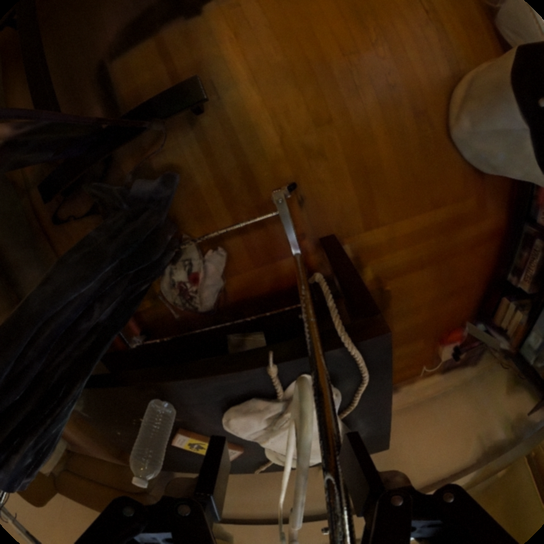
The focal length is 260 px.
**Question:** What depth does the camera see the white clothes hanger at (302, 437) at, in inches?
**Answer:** Roughly 4.0in.

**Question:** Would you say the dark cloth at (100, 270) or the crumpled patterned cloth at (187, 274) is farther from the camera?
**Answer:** The crumpled patterned cloth.

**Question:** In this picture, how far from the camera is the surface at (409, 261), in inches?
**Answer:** Roughly 31.7in.

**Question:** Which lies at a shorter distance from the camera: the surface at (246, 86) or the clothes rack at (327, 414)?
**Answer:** The clothes rack at (327, 414).

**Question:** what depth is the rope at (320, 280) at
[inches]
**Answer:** Roughly 17.8in.

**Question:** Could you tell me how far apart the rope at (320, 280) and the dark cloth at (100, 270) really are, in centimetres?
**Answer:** Roughly 41.5cm.

